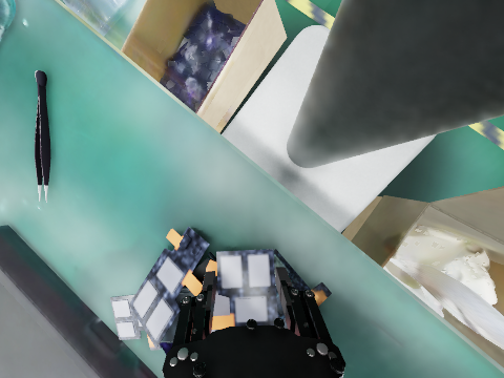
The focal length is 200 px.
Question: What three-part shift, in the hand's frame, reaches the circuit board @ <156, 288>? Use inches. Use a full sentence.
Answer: In gripper coordinates, the offset from the fingertips to the circuit board @ <156, 288> is 3 inches left, 1 inch down and 0 inches forward.

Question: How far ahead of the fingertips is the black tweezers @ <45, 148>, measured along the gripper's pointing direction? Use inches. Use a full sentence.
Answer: Projected onto the approach axis, the distance from the fingertips to the black tweezers @ <45, 148> comes to 3 inches.

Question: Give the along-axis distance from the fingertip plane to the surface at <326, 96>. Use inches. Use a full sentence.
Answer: The axial distance from the jaws to the surface at <326, 96> is 2 inches.

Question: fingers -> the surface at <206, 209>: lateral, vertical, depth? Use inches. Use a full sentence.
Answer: Using the gripper's own axes, the move from the fingertips to the surface at <206, 209> is 1 inch left, 2 inches up and 1 inch forward.

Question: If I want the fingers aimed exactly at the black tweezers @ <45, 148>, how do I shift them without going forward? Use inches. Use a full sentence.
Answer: The planar move that aligns the end effector with the black tweezers @ <45, 148> is 9 inches left and 4 inches up.

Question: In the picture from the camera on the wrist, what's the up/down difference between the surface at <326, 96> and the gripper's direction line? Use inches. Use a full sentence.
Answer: Aligning the fingers with the surface at <326, 96>, as seen in the wrist camera, takes a vertical move of 6 inches up.

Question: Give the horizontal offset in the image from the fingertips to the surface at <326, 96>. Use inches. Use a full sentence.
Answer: The TCP must translate sideways to align with the surface at <326, 96>, by 3 inches right.

